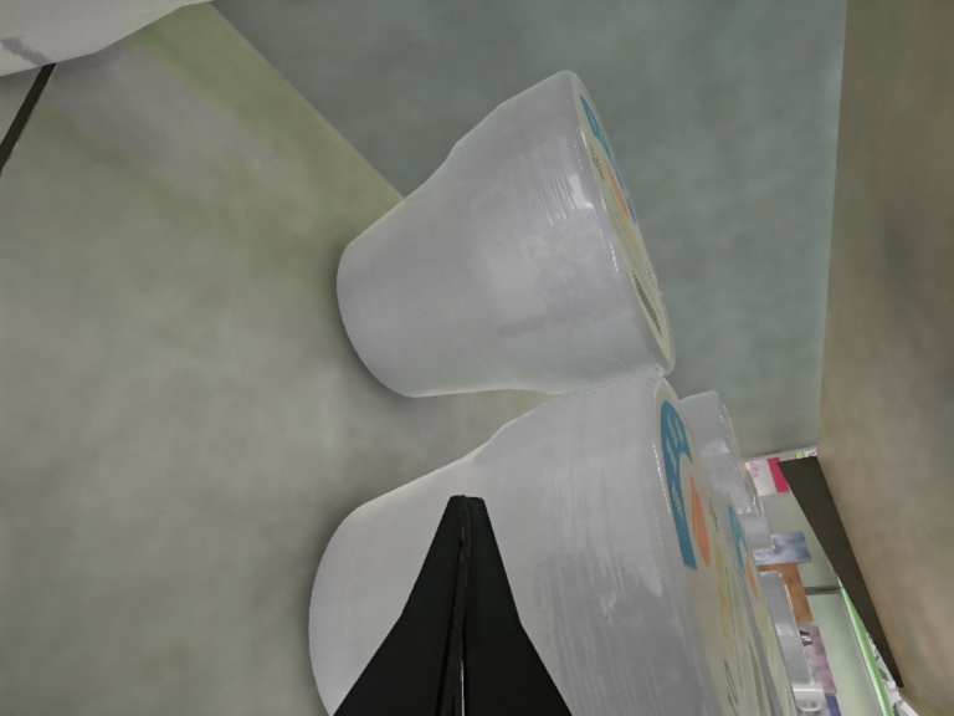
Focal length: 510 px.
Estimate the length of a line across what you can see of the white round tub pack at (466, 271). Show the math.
Physical size ~ 15.3 cm
Opposite edges: (340, 314), (637, 215)
Size in the image = sqrt((637 - 340)**2 + (314 - 215)**2) = 313 px
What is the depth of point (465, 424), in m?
0.333
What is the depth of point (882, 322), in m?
0.359
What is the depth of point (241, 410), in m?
0.188
